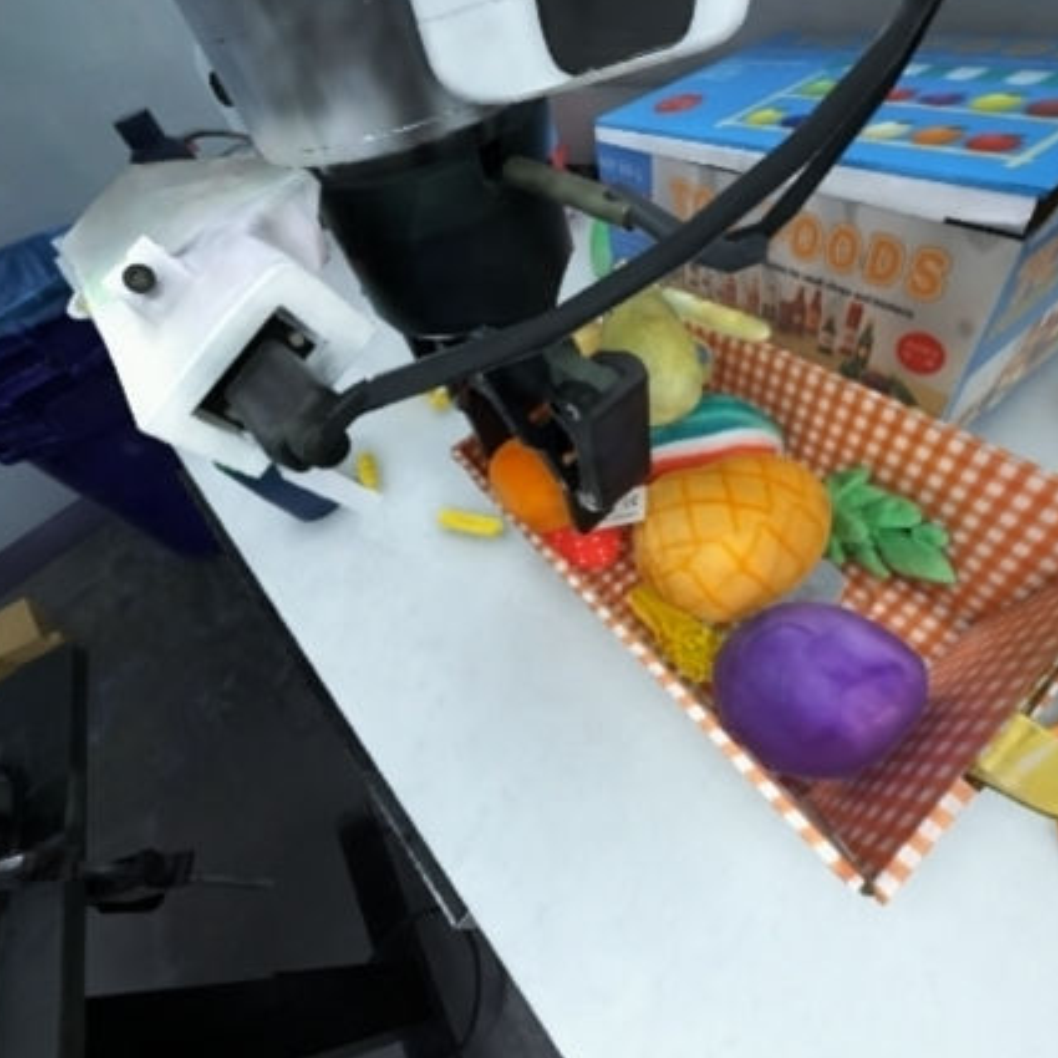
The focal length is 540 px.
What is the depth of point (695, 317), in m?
0.282
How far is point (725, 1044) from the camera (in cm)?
21.5
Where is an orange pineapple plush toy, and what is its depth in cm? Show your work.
Location: (765, 538)
Edge pixels: (634, 553), (918, 507)
Size in pixels = √((918 − 634)² + (553 − 507)²) = 288 px
True size ≈ 13.5 cm
Depth = focal length × true size ÷ size in pixels = 540 × 13.5 ÷ 288 = 25.3 cm
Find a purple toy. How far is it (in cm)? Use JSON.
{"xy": [830, 705], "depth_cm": 20.9}
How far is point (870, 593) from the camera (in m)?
0.304
